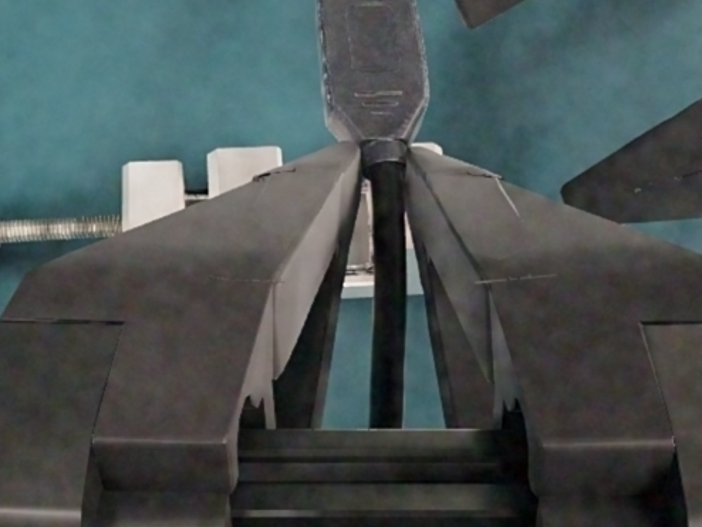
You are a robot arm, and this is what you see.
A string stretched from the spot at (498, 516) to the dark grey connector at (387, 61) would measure 9.9 centimeters.
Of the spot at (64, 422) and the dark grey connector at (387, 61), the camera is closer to the spot at (64, 422).
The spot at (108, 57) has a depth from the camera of 23.5 centimeters.
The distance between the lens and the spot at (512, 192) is 13.0 centimeters.
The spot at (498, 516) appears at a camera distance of 8.3 centimeters.
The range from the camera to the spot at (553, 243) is 10.5 centimeters.
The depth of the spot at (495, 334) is 9.3 centimeters.
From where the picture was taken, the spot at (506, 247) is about 10.4 centimeters away.
